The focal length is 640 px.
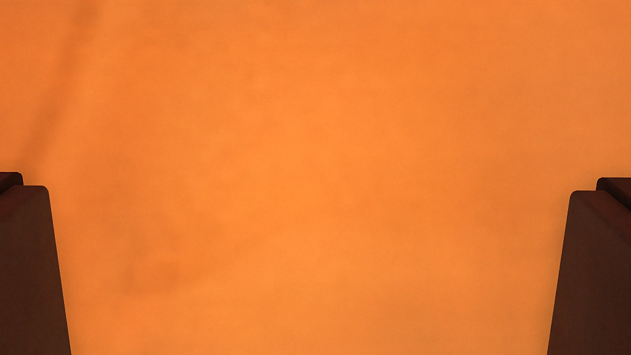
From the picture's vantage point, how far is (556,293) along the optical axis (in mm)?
65

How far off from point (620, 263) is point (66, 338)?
5.4 cm

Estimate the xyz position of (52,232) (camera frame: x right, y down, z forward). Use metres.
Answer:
(-0.026, 0.005, 0.063)

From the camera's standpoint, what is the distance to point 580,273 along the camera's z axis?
0.059 meters

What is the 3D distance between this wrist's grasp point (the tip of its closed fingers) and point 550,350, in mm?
26

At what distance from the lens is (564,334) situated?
6.3 cm

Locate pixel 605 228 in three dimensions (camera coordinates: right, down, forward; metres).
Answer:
(0.025, 0.004, 0.054)

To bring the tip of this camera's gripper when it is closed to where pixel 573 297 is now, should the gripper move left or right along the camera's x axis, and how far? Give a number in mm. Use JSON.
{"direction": "right", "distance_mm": 25}

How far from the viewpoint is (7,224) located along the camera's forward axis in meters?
0.054

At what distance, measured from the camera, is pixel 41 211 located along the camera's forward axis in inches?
2.38

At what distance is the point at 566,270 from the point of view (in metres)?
0.062

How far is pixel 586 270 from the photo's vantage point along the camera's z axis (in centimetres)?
5.8

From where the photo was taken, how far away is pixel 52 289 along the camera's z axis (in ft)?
0.207

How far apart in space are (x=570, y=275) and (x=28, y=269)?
51 millimetres

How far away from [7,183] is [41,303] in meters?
0.012

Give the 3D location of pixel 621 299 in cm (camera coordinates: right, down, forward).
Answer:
(2.5, 1.0, 5.1)

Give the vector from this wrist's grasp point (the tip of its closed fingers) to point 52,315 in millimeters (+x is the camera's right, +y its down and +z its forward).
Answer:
(-25, 0, -3)

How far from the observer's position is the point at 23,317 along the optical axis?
57mm
